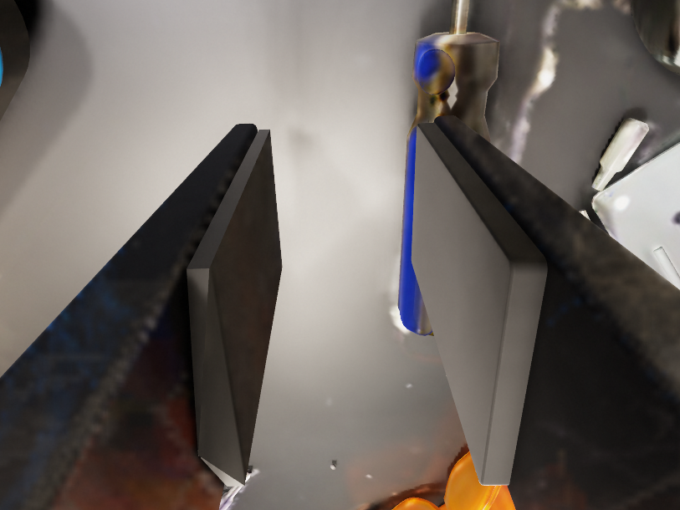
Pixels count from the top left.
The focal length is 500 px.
**Question:** The small whitish stepped rod at <631, 140> is how far from the camera?
**Answer:** approximately 4.6 inches

**Question:** Which lies at a shorter distance from the camera: the surface at <209, 46> or the surface at <464, 507>?
**Answer:** the surface at <209, 46>

**Question:** i need the depth for the surface at <350, 456>
**Answer:** approximately 6.9 inches

